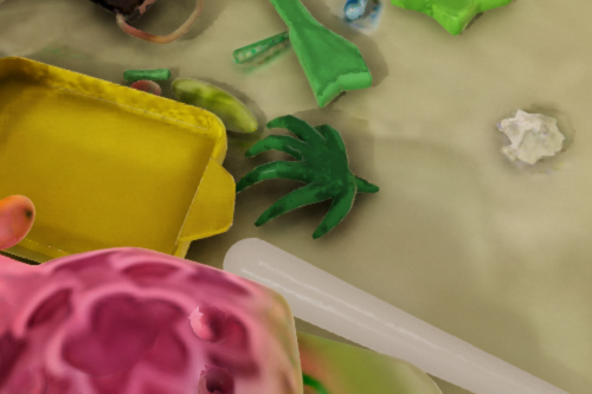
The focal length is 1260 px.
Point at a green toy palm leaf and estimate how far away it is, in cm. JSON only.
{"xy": [328, 159], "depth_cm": 44.2}
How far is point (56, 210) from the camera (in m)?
0.436
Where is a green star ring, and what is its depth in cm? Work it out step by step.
Pixel: (458, 10)
Opposite edges: (391, 1), (511, 1)
Apparent size = 511 - 391 = 120 px
Real size ≈ 4.8 cm
Distance = focal length * real size / apparent size = 1260 * 4.8 / 120 = 50.4 cm
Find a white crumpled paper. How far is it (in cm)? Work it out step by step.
Pixel: (532, 143)
Opposite edges: (499, 130), (562, 147)
Apparent size = sqrt((562 - 499)^2 + (147 - 130)^2) = 65 px
Real size ≈ 2.4 cm
Distance = focal length * real size / apparent size = 1260 * 2.4 / 65 = 46.5 cm
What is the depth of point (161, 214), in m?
0.436
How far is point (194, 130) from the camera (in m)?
0.457
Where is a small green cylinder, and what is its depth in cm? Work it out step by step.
Pixel: (154, 73)
Opposite edges: (123, 75), (170, 74)
Apparent size = sqrt((170 - 123)^2 + (75 - 74)^2) = 47 px
Real size ≈ 1.8 cm
Distance = focal length * real size / apparent size = 1260 * 1.8 / 47 = 48.3 cm
